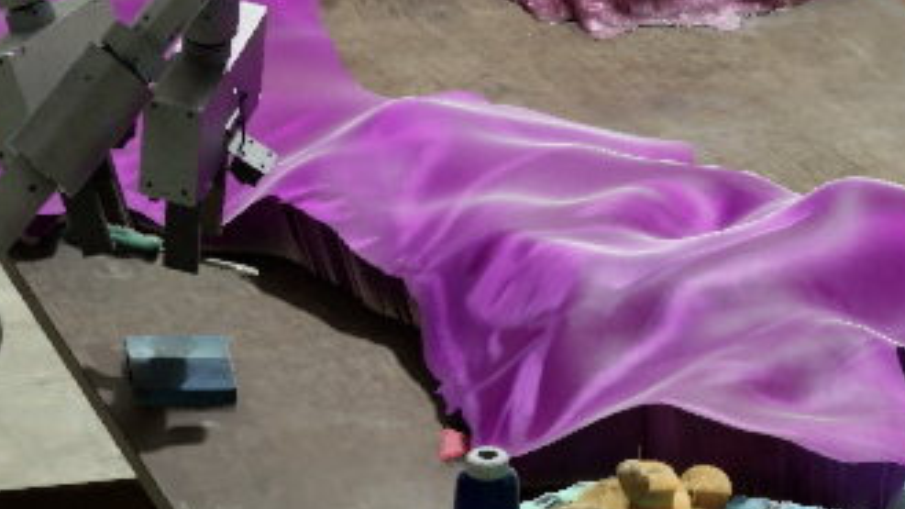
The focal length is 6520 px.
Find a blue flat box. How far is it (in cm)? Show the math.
Position in the image: (169, 370)
Edge pixels: (129, 371), (233, 371)
Apparent size = 233 − 129 = 104 px
Real size ≈ 7.6 cm
Depth = focal length × real size / apparent size = 6520 × 7.6 / 104 = 476.5 cm
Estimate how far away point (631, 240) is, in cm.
484.8
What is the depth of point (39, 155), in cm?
452.7
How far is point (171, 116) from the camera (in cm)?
462.3
